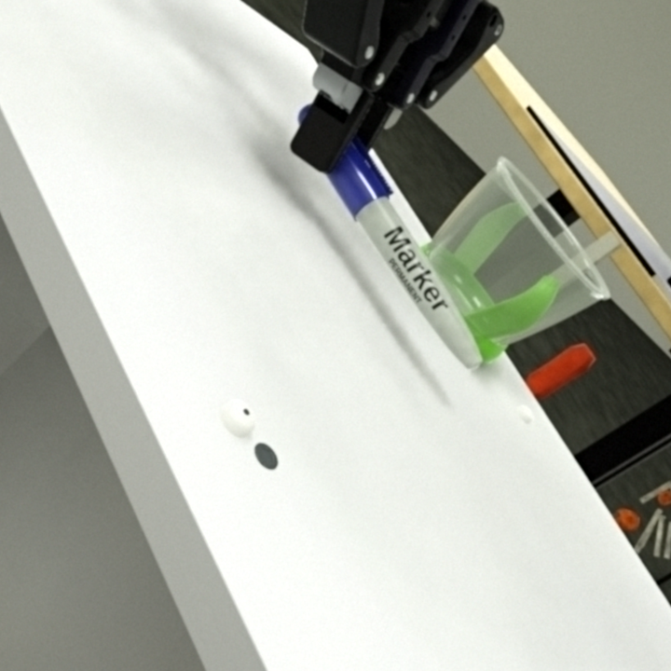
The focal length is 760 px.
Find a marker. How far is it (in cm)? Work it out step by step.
Position in the image: (378, 231)
Edge pixels: (368, 204), (477, 367)
Apparent span = sqrt((477 - 368)^2 + (367 - 204)^2) = 196 px
Physical span: about 8.1 cm
Distance = focal length * physical span / apparent span = 760 * 8.1 / 196 = 31.4 cm
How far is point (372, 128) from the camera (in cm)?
32.6
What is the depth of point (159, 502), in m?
0.17
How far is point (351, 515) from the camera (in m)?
0.22
